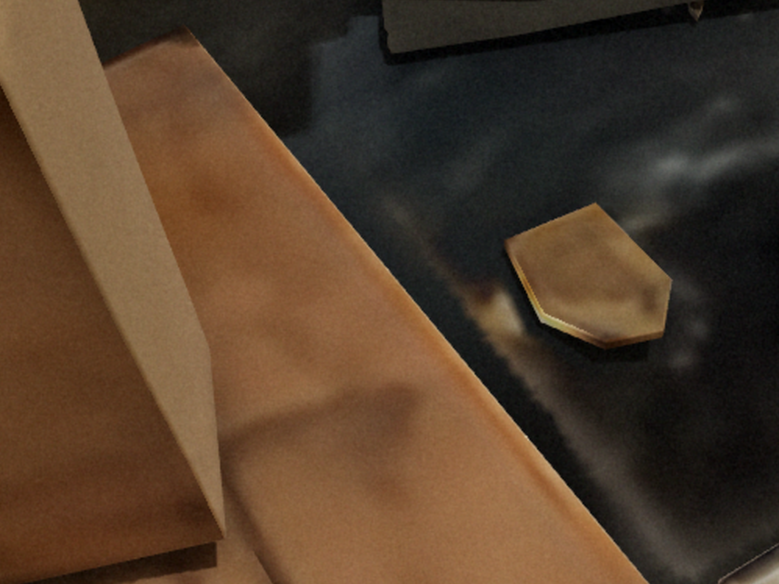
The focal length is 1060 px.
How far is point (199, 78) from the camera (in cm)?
23.4
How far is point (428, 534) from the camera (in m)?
0.167
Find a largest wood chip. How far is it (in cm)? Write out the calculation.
Pixel: (553, 266)
Endpoints: (535, 310), (649, 257)
Size in pixels = sqrt((649 - 535)^2 + (310 - 257)^2) = 126 px
Physical size: about 2.6 cm
Depth = focal length * physical size / size in pixels = 1060 * 2.6 / 126 = 21.9 cm
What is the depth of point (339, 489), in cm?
17.3
